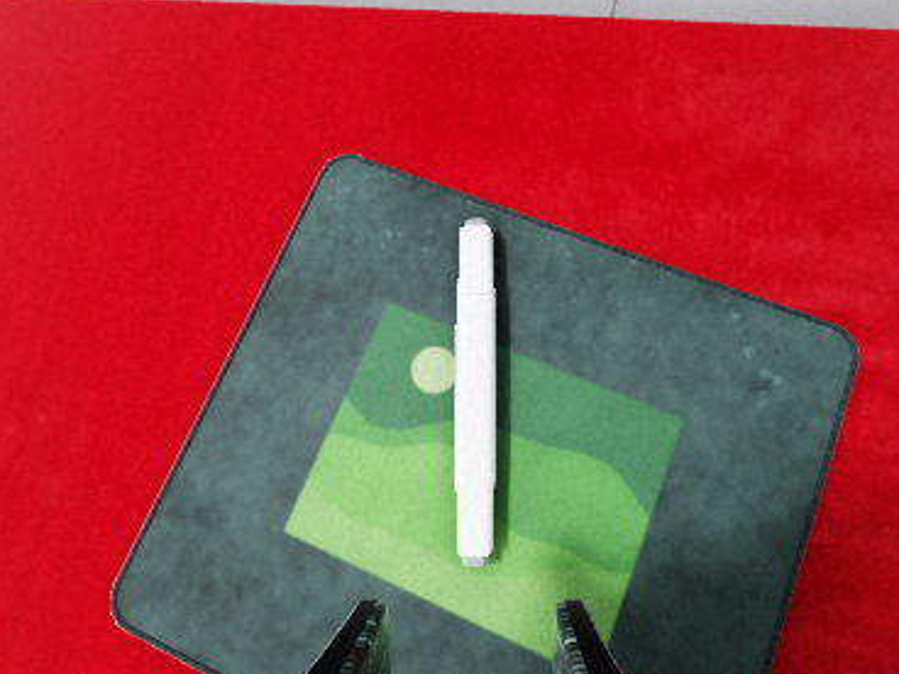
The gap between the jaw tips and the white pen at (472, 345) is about 0.110 m.
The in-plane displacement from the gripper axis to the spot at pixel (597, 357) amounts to 0.053 m right and 0.041 m up.
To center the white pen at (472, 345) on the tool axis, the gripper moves 0.005 m left and 0.049 m up.
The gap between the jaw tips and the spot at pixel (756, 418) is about 0.155 m.
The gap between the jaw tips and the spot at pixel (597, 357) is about 0.128 m.
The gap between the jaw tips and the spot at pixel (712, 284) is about 0.176 m.
